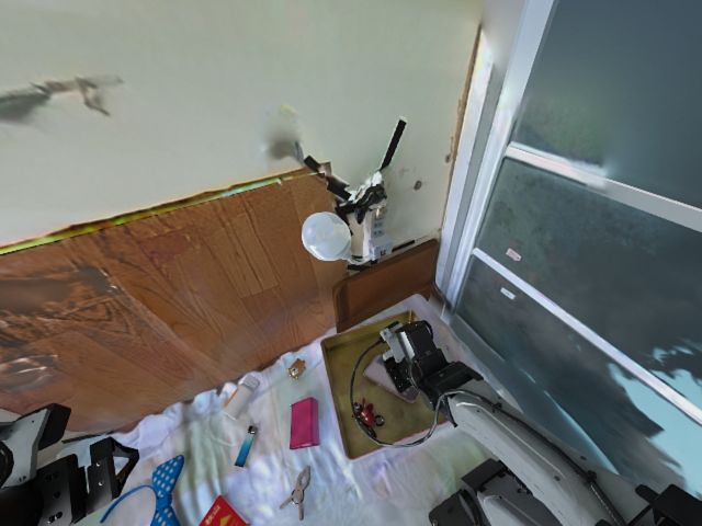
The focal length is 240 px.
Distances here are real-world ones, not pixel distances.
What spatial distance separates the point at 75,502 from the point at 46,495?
0.092ft

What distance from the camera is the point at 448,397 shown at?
346 millimetres

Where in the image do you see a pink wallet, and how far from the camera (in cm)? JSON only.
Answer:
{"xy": [297, 441], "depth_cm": 57.0}

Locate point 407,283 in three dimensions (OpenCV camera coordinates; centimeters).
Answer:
(18.4, 6.6, 79.5)

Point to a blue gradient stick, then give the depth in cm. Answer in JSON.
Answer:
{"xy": [253, 432], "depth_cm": 60.9}

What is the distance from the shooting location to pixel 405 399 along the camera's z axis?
625 mm

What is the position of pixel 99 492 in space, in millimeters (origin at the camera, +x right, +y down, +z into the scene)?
(-284, 259, 276)

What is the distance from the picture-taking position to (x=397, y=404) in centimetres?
62.4

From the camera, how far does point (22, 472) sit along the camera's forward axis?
254mm

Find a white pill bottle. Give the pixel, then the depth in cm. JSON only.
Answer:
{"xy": [240, 393], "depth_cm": 64.3}

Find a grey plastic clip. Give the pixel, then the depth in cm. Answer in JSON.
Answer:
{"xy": [299, 488], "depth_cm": 51.9}

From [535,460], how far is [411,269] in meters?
0.547

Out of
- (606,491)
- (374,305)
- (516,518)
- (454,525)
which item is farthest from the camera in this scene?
(374,305)

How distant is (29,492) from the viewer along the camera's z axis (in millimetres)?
250

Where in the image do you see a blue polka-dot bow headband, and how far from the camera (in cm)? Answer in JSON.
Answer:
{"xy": [167, 479], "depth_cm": 55.7}

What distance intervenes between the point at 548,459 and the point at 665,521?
2.80 inches

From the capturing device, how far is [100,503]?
0.895ft

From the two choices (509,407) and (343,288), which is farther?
(343,288)

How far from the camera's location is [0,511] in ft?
0.737

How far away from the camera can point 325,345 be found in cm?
73.0

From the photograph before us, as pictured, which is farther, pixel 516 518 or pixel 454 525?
pixel 454 525

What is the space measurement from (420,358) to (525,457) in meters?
0.189
